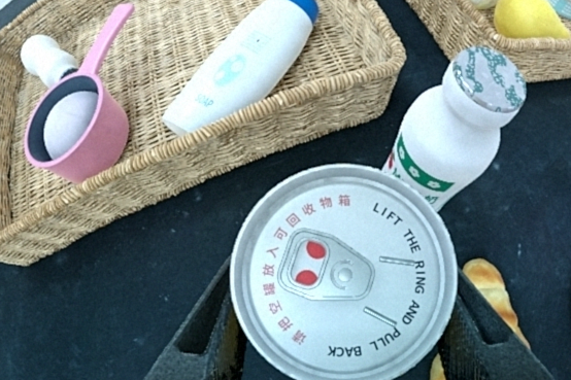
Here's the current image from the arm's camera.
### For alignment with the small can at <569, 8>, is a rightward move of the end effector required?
Yes

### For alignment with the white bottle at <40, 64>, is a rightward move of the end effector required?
No

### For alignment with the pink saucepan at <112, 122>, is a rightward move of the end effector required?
No

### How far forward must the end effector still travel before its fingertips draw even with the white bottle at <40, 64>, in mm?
About 187mm

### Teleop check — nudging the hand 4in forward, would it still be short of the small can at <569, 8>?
Yes

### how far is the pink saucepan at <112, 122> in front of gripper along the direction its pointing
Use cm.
About 13.2cm

